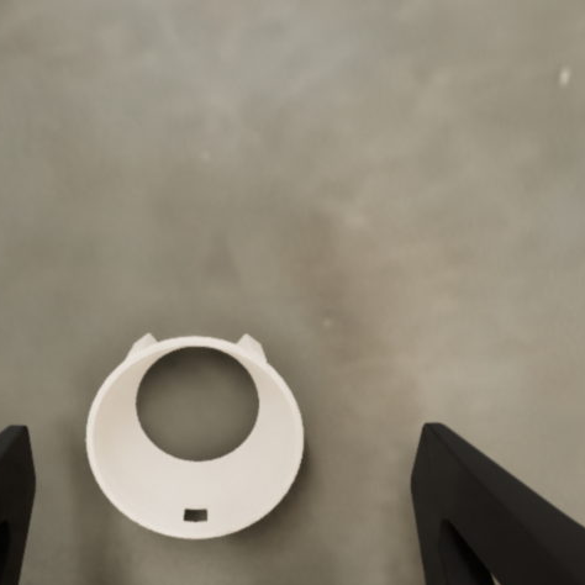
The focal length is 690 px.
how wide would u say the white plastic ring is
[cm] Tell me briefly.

Just about 3.8 centimeters.

